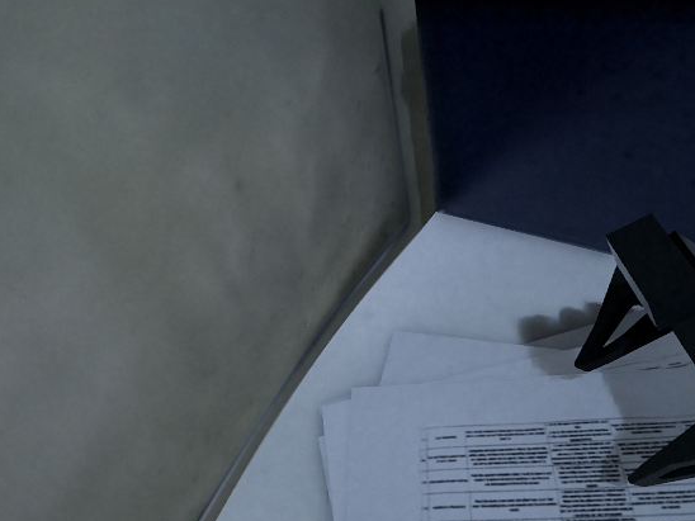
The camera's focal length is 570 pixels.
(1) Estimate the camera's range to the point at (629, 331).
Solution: roughly 352 mm
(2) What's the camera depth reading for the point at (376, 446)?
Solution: roughly 397 mm
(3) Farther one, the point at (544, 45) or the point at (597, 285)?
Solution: the point at (597, 285)
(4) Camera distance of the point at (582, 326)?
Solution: roughly 443 mm
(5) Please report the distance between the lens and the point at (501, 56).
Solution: roughly 408 mm
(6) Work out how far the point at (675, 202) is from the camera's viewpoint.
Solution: roughly 416 mm
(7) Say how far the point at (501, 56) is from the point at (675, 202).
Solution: roughly 173 mm
